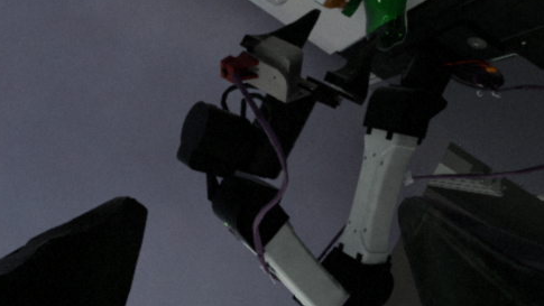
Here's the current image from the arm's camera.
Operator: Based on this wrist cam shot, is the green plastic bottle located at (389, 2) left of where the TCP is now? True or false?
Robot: False.
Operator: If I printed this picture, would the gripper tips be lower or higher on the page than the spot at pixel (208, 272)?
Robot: Higher.
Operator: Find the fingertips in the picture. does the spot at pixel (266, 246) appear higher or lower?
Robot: Lower.
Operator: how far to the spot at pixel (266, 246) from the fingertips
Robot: Approximately 357 millimetres.
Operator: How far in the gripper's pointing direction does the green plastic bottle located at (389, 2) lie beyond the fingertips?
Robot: Approximately 374 millimetres.
